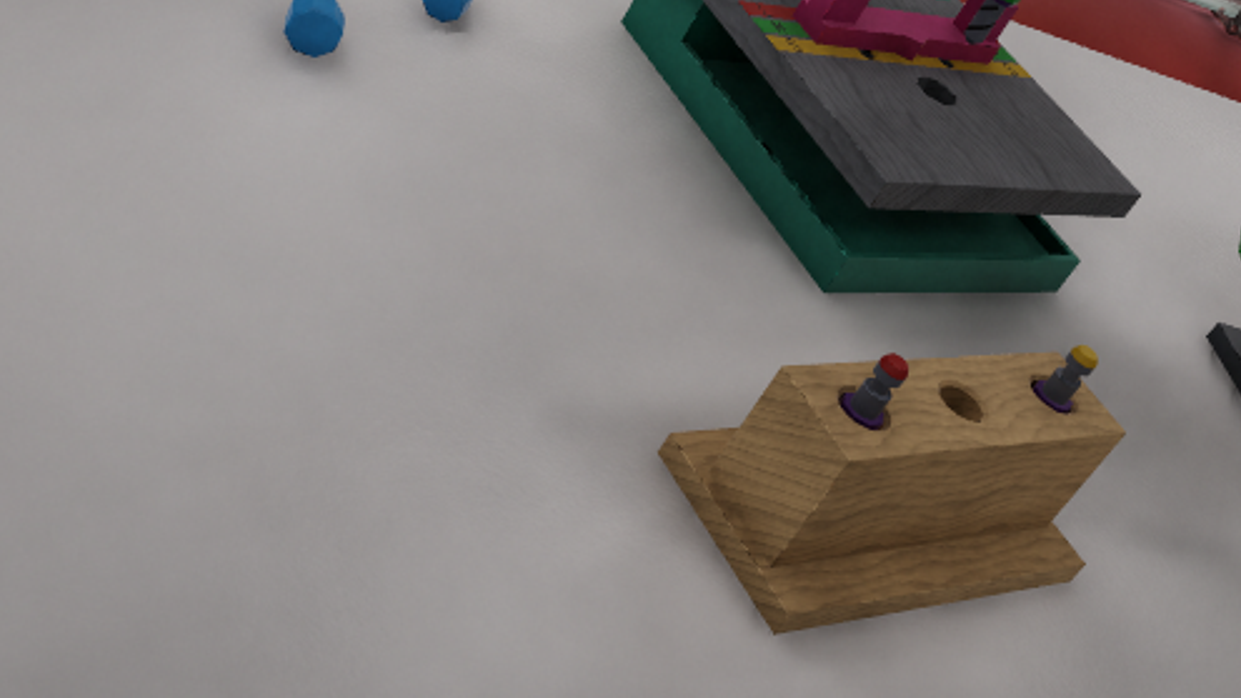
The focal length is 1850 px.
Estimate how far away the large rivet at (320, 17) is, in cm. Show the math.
True size ~ 2.3 cm
Edge pixels: (288, 7), (345, 26)
Size in pixels = sqrt((345 - 288)**2 + (26 - 7)**2) = 60 px
Depth = focal length * true size / size in pixels = 1850 * 2.3 / 60 = 70.9 cm
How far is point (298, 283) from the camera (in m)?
0.605
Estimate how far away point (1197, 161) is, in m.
1.046
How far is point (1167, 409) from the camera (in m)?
0.804
